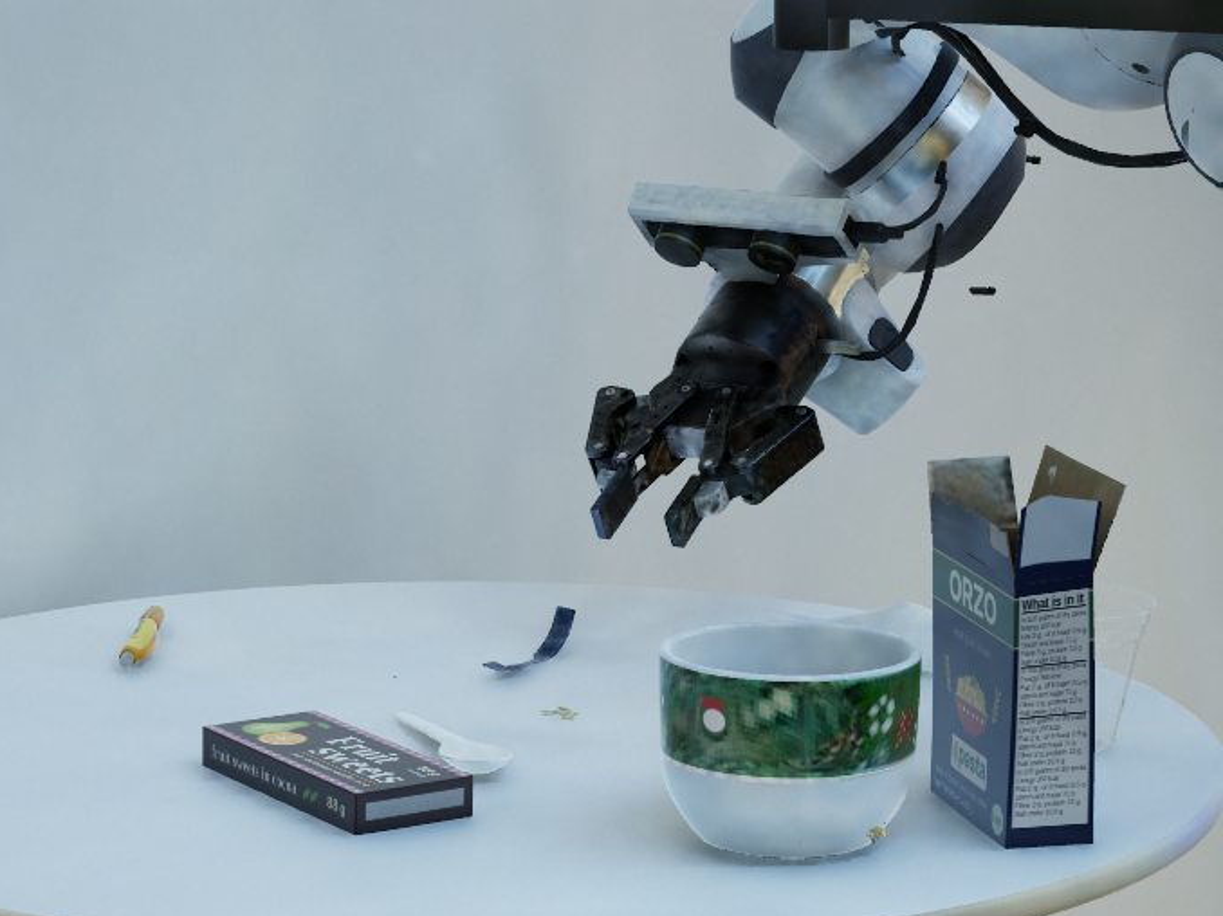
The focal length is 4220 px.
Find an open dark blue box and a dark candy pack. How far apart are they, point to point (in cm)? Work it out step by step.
Open dark blue box: at (1003, 588), depth ≈ 191.4 cm
Dark candy pack: at (258, 756), depth ≈ 202.2 cm
Difference across the image ≈ 35.4 cm
Depth difference = 202.2 - 191.4 = 10.8 cm
Total distance = √(difference across the image² + depth difference²) = √(35.4² + 10.8²) = 37.0 cm
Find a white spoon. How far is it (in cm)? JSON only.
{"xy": [468, 756], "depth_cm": 207.9}
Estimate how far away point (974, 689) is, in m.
1.960
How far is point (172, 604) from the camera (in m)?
2.438
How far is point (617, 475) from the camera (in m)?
2.320
